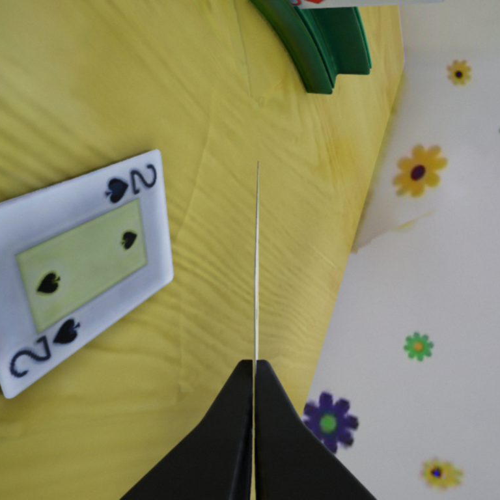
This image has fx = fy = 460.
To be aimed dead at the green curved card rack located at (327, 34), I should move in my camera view up.
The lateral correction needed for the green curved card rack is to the right.
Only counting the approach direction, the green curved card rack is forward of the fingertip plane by 21.3 centimetres.
